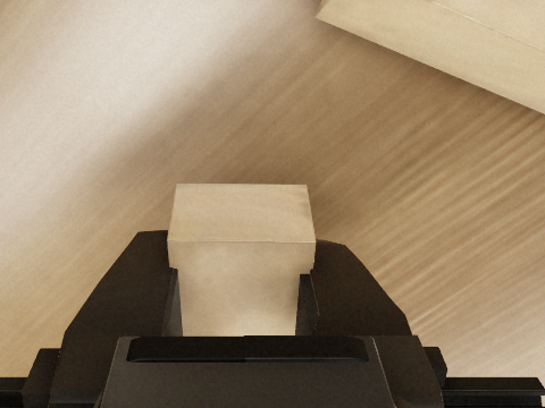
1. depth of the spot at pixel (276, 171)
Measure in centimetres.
Around 15.7 cm
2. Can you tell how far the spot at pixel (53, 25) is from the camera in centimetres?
Around 13.7 cm
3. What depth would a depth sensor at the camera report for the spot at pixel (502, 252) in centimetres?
Around 17.2 cm
